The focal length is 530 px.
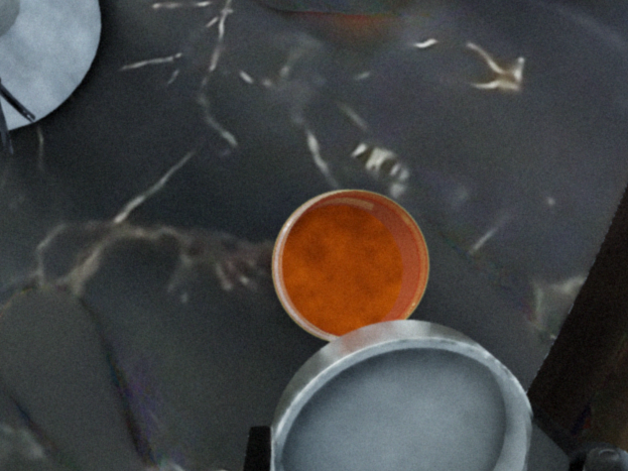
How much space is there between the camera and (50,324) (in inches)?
13.53

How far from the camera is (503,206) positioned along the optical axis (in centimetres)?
37.3

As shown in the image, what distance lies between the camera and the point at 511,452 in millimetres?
148

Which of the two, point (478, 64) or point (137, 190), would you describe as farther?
point (478, 64)

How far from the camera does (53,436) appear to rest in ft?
1.100

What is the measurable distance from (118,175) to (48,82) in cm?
8.6

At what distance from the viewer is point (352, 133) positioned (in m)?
0.370

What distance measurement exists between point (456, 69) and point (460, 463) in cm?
30.8

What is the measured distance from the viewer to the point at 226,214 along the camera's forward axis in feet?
1.179

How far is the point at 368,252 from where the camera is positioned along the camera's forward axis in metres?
0.320

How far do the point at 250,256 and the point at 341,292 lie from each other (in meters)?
0.078

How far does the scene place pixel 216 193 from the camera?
0.360 meters

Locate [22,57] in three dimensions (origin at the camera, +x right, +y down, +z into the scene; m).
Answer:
(-0.188, -0.118, 0.296)

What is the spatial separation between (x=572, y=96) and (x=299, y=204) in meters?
0.239

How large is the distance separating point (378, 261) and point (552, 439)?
0.662 ft

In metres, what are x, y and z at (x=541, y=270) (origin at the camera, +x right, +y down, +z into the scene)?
(0.170, 0.025, 0.370)

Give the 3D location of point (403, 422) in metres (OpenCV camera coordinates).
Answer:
(0.027, 0.056, 0.152)

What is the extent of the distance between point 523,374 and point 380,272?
0.146m

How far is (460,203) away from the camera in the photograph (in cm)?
37.1
